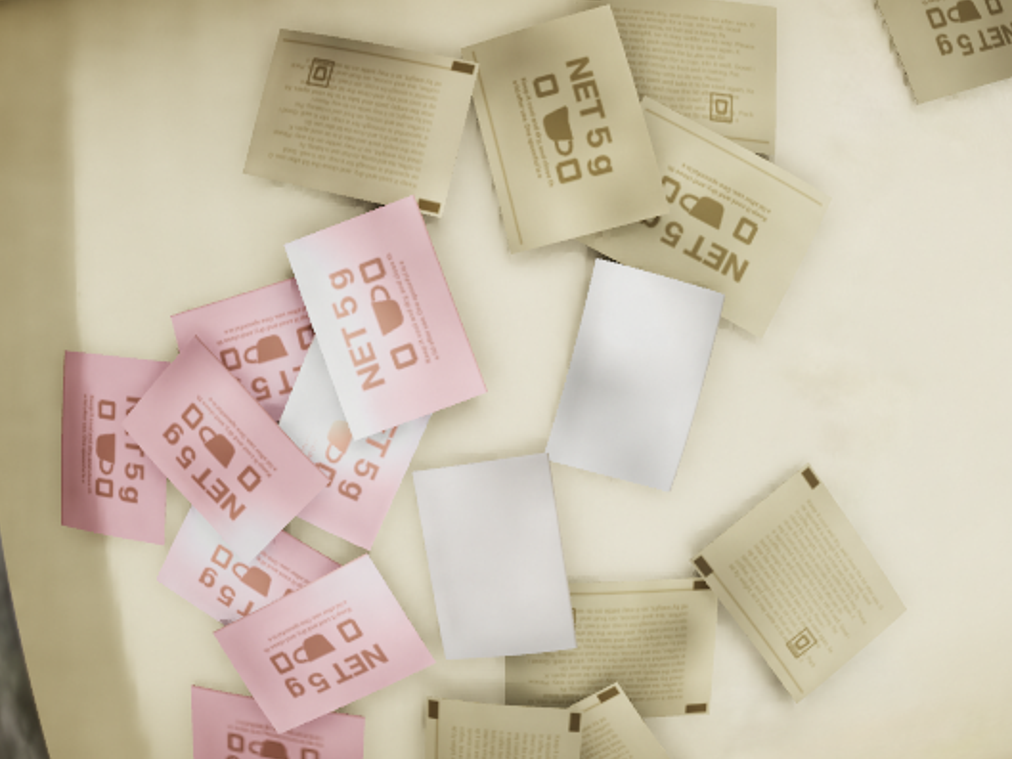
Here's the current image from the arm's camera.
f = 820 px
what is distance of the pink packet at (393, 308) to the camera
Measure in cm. 22.2cm.
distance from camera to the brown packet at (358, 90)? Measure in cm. 22.9cm.
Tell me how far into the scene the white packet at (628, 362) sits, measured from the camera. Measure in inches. 8.7in.
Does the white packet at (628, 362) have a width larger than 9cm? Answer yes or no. No.
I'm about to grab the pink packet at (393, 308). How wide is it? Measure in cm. 3.9cm.
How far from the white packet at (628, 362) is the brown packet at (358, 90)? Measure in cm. 10.8cm.
